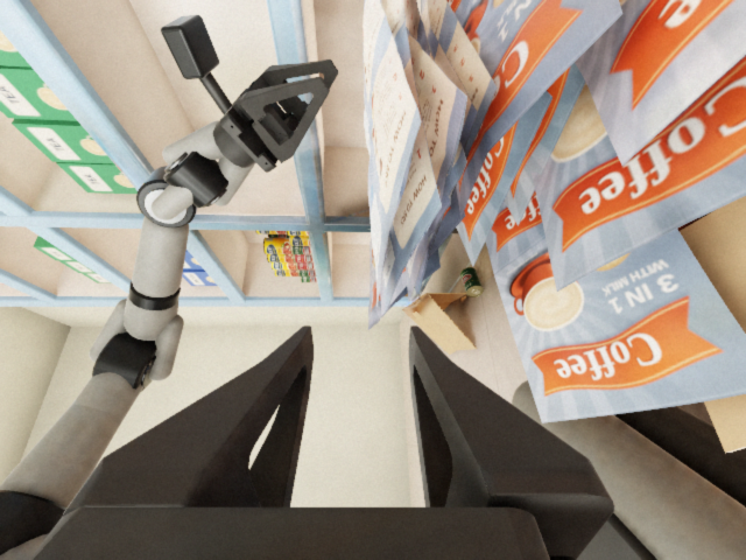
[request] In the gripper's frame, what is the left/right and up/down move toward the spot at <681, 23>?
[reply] 9.9 cm right, 10.1 cm up
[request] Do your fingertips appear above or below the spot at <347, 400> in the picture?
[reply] above
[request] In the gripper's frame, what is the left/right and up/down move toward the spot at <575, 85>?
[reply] 10.4 cm right, 8.4 cm up
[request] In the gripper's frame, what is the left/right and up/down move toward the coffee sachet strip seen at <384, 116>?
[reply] 1.0 cm right, 7.1 cm up
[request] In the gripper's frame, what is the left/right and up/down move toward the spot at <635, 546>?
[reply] 20.0 cm right, 20.9 cm down
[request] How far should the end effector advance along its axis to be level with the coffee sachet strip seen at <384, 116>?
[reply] 8.1 cm
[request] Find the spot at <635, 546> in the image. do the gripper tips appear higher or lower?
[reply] higher
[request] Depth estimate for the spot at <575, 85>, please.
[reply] 16.1 cm
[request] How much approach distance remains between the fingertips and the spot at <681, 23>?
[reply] 2.9 cm
